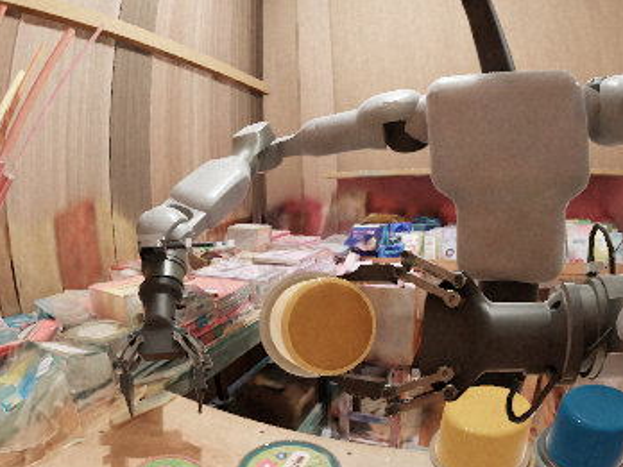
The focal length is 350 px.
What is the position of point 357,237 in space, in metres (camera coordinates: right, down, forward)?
(0.222, 0.018, 1.686)

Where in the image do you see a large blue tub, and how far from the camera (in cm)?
(604, 421), 21.8 cm

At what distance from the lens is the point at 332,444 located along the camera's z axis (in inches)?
16.84

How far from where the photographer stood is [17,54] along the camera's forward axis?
76.6cm

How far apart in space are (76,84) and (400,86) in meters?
1.724

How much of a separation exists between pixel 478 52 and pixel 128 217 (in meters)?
1.359

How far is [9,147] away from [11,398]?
0.471 m

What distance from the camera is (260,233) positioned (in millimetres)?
1639

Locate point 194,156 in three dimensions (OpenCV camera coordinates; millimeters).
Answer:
(-602, -393, 1689)

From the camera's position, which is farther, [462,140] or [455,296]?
[462,140]

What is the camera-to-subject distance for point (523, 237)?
0.528m

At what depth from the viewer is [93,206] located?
45.83 inches

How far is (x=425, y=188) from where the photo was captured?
1.853 metres

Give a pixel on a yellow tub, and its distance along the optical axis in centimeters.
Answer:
[339,330], 26.1 centimeters

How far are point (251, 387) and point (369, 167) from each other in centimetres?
141.3

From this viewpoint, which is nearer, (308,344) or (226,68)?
(308,344)

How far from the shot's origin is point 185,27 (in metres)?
1.523

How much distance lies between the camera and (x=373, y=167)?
2066 mm

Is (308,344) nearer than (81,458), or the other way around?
(308,344)
